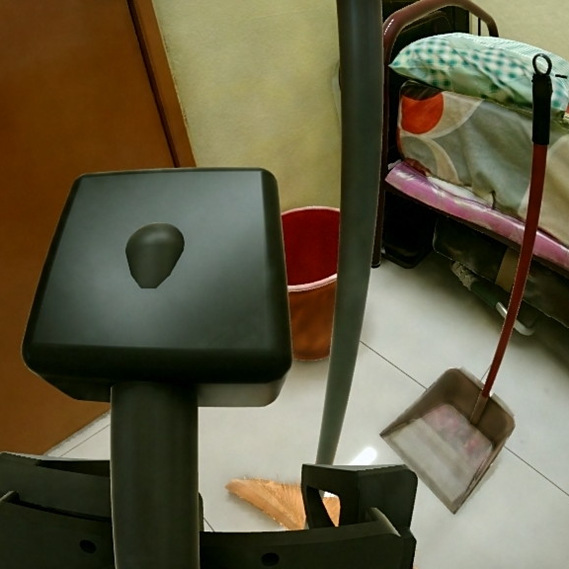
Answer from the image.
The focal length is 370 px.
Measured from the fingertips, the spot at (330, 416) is 5 inches away.
